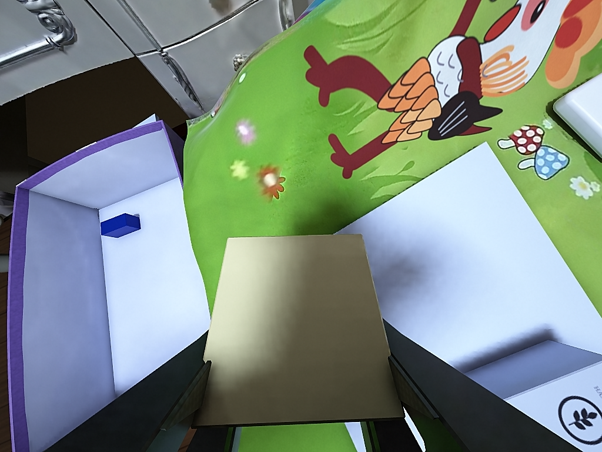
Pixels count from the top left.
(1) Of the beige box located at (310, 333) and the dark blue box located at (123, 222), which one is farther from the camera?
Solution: The dark blue box.
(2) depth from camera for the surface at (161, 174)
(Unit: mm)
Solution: 352 millimeters.
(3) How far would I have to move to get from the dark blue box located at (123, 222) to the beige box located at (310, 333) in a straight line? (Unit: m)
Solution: 0.407 meters.
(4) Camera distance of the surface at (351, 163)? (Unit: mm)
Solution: 208 millimeters.
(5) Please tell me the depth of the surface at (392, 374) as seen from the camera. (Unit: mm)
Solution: 50 millimeters.
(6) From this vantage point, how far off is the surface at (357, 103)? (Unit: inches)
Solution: 7.4 inches.
